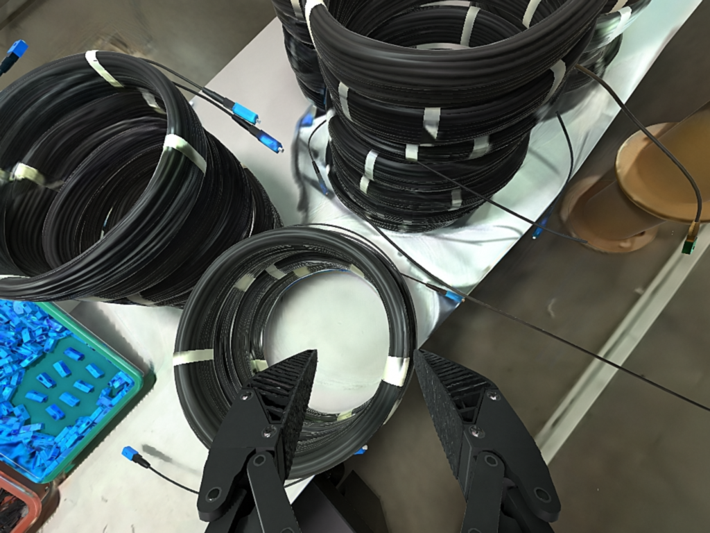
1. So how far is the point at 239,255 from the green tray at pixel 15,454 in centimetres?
~53.0 cm
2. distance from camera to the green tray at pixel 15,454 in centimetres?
~41.8 cm
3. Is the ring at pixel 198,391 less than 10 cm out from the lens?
No
